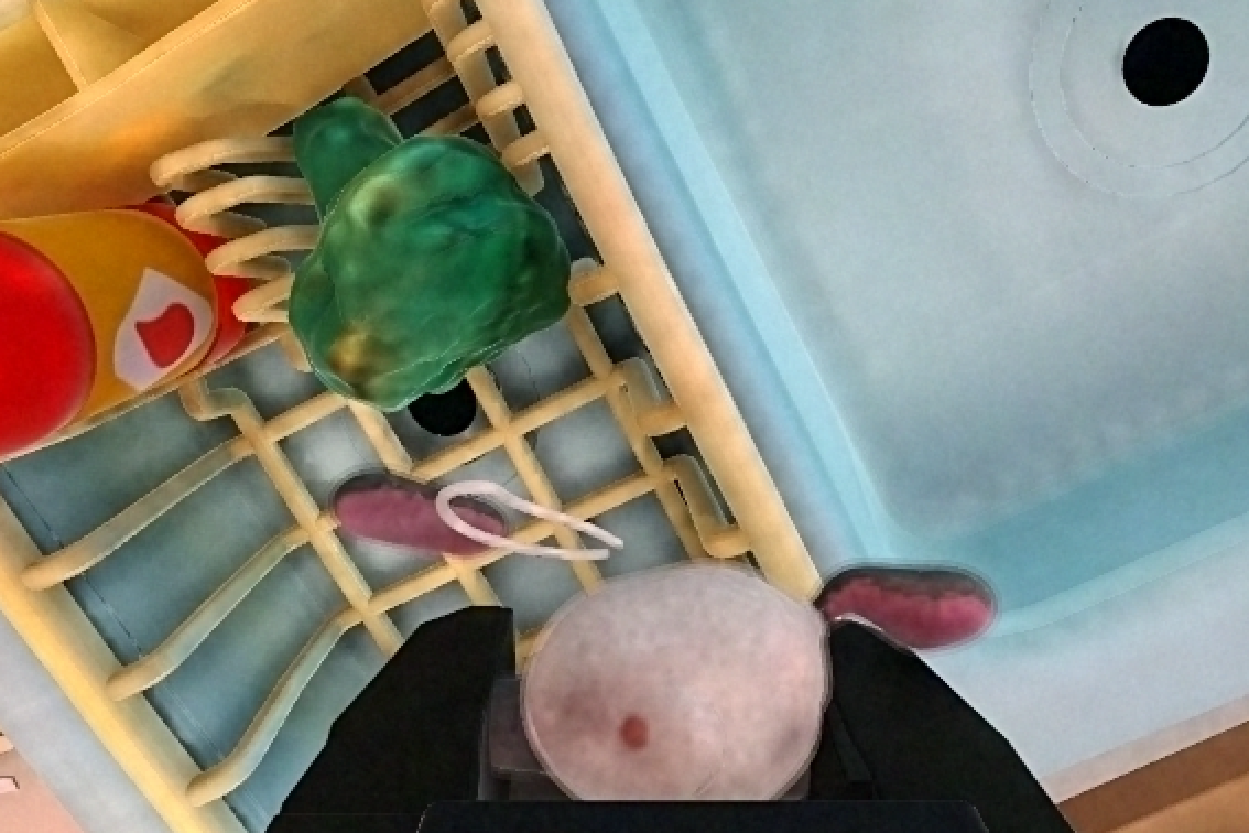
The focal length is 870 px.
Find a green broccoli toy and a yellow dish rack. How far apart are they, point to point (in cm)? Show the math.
Green broccoli toy: at (402, 276), depth ≈ 12.9 cm
Yellow dish rack: at (254, 29), depth ≈ 13.5 cm
Gap in the image plane ≈ 4.6 cm
Depth gap = 13.5 − 12.9 = 0.6 cm
Total distance = √(gap in the image plane² + depth gap²) = √(4.6² + 0.6²) = 4.6 cm
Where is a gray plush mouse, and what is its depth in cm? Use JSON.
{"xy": [719, 648], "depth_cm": 8.6}
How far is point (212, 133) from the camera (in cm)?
15.9
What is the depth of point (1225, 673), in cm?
16.1
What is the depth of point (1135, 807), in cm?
30.9
